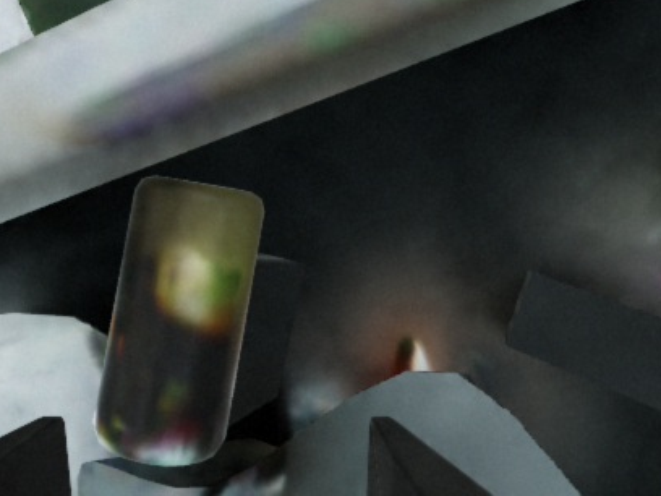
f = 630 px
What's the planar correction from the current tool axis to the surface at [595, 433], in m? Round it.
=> right by 0.08m / down by 0.03m
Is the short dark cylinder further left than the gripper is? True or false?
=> true
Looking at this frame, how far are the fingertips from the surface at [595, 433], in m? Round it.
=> 0.10m
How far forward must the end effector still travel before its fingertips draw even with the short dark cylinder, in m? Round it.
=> 0.02m
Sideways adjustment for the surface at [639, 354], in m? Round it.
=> right by 0.08m
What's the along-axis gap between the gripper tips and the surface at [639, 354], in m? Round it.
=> 0.04m
